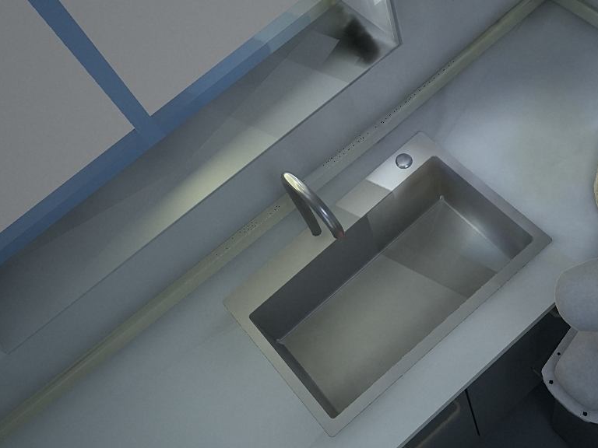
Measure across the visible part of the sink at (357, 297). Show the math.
Real span ≈ 60.8 cm
Endpoints: (276, 370), (484, 183)
Span in pixels = sqrt((484 - 276)^2 + (370 - 183)^2) = 280 px
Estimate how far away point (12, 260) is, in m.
1.556
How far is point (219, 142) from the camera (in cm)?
154.5
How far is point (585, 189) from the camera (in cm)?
152.6
